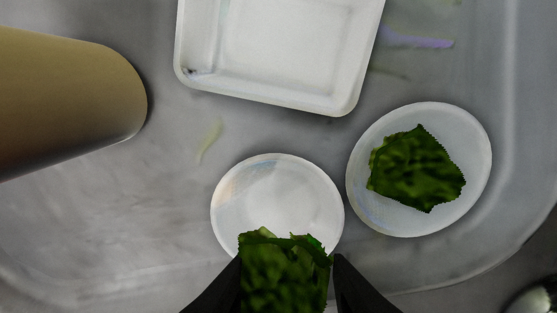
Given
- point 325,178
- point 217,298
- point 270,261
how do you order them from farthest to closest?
point 325,178 → point 270,261 → point 217,298

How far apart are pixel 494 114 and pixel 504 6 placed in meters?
0.050

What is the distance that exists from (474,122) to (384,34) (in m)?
0.062

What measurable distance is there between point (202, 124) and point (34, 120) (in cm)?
6.8

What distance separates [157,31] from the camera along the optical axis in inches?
4.55

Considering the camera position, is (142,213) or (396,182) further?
(142,213)

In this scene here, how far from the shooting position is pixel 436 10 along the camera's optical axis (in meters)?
0.111

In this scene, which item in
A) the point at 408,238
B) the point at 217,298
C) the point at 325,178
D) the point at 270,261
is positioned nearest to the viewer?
the point at 217,298

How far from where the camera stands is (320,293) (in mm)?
93

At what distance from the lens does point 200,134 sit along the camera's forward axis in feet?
0.429

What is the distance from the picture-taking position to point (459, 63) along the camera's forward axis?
118mm

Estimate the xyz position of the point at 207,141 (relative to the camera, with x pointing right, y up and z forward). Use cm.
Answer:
(-4.1, 0.9, 13.2)

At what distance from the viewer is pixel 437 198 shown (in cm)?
11.8

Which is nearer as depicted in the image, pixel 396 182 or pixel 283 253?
pixel 283 253

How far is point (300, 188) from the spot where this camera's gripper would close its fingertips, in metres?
0.045

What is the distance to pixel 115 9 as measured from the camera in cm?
11.3

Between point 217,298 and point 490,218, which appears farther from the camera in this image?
point 490,218

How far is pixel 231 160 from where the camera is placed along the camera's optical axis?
135mm

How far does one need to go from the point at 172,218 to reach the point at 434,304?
0.200m

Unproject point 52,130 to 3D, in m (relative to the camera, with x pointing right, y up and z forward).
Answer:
(-0.075, 0.009, 0.075)

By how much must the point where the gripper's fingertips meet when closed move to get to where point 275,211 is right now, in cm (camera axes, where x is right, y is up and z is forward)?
(-0.7, 1.5, 3.8)

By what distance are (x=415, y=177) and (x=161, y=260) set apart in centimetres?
17.2

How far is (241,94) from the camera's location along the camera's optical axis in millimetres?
103

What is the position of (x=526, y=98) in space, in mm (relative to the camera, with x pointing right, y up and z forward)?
(118, 28, 107)

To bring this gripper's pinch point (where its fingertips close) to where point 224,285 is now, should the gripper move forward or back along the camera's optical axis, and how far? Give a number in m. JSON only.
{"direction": "back", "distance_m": 0.029}

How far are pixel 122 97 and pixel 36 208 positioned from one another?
115 mm

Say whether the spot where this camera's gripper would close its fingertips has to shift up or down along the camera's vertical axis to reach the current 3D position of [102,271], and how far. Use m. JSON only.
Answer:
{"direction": "down", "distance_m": 0.033}
